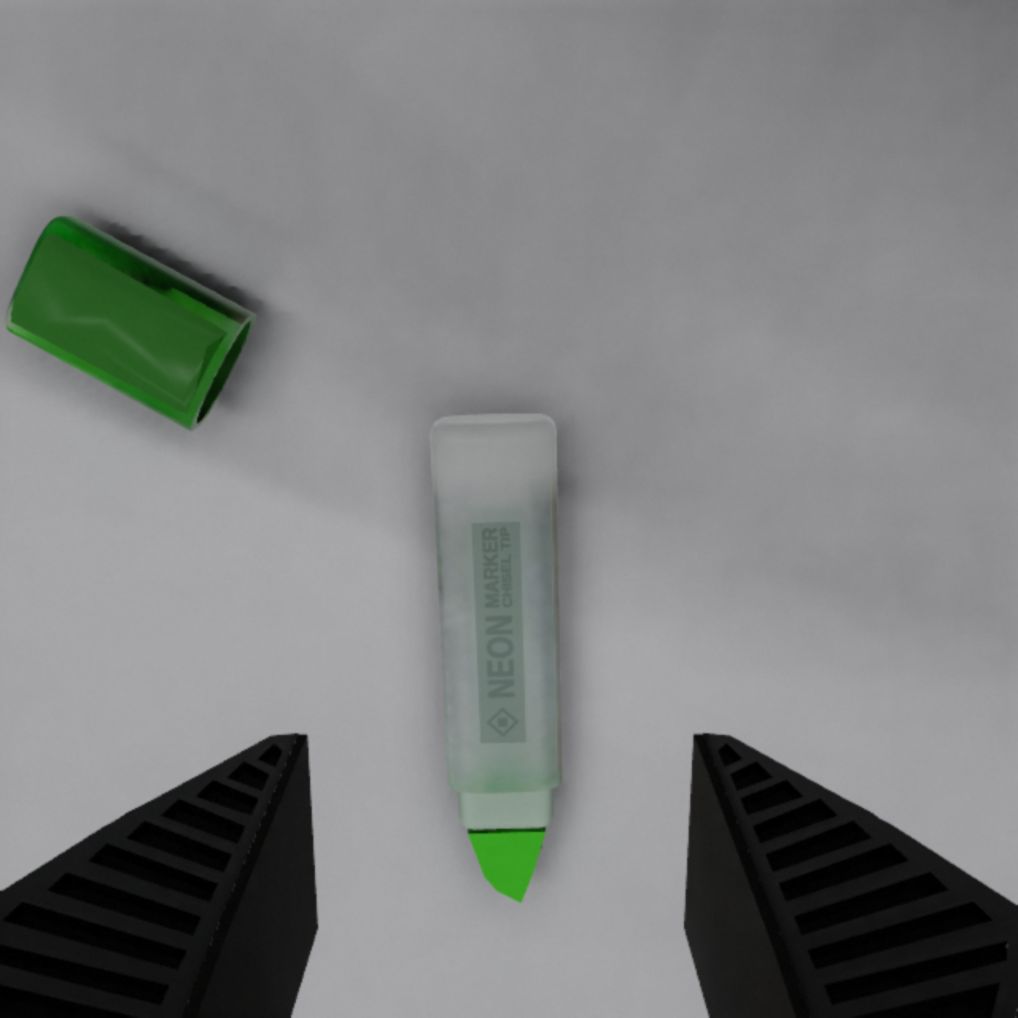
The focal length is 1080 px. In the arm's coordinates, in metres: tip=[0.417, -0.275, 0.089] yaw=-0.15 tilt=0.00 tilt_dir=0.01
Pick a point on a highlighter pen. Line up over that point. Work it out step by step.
Highlighter pen: at (487, 485)
Going straight down, the gripper lands at: (502, 614)
Error right in the image ~ -0.003 m
Error up in the image ~ 0.025 m
Image right, in the arm's axes = (cos(yaw), sin(yaw)) = (cos(-0.15), sin(-0.15)) = (0.989, -0.149)
Image up, in the arm's axes = (-sin(yaw), cos(yaw)) = (0.149, 0.989)
Move = error right * image right + error up * image up = -0.003 * (0.989, -0.149) + 0.025 * (0.149, 0.989) = (0.001, 0.025) m
Target = tip + move = (0.417, -0.275) + (0.001, 0.025) = (0.418, -0.250) m
Length of the move = sqrt(0.001**2 + 0.025**2) = 0.025 m
Lined up already (within 0.02 m)? 0.025 >= 0.02, so no
